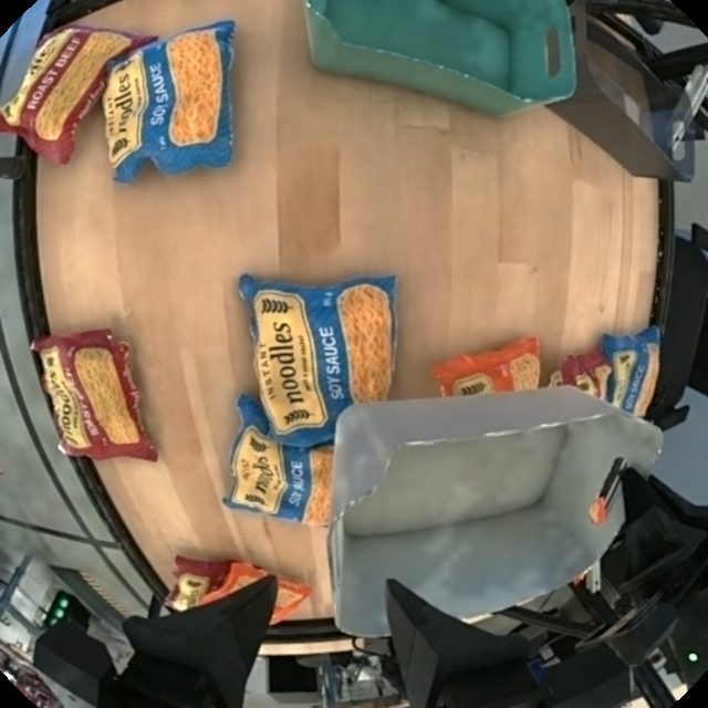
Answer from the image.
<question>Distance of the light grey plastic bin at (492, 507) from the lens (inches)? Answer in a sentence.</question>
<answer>It's roughly 9.1 inches from the lens.</answer>
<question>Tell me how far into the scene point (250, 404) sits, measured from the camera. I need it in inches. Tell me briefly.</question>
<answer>Roughly 10.0 inches from the viewpoint.</answer>
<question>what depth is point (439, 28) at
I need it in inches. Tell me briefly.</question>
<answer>7.1 inches or so.</answer>
